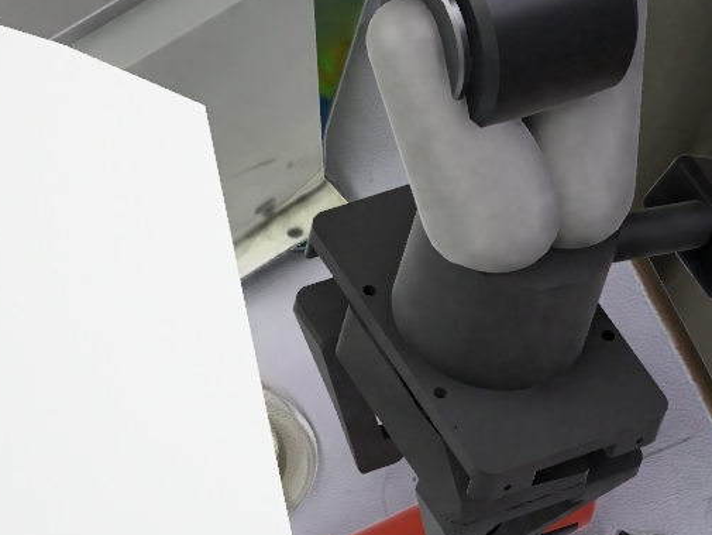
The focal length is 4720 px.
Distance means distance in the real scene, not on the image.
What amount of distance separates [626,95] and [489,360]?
8.5cm

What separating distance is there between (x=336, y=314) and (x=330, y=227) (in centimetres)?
3.1

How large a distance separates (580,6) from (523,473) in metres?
0.138

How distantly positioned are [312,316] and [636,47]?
0.138 metres

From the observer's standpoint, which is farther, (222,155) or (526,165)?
(222,155)

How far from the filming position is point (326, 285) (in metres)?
1.381

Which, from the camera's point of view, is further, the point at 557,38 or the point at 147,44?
the point at 147,44

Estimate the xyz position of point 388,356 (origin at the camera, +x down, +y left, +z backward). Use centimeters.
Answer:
(2.5, -0.9, -133.7)

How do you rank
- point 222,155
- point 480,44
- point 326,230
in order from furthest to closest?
point 222,155 > point 326,230 > point 480,44

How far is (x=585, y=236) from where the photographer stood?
4.274 ft

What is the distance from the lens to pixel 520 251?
1.291m

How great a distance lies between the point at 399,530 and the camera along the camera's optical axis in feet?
4.639

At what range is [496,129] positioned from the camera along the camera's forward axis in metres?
1.279

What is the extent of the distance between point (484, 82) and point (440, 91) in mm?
14

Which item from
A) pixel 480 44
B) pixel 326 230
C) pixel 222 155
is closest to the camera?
pixel 480 44

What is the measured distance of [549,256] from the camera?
1305mm

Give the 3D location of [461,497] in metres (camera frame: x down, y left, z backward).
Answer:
(0.065, -0.030, -1.325)

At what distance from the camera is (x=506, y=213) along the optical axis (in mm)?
1284

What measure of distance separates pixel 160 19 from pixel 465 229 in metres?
0.156

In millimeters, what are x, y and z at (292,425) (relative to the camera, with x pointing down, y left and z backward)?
(49, 20, -1465)

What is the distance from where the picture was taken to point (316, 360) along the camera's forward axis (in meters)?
1.391

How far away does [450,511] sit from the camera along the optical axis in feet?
4.361
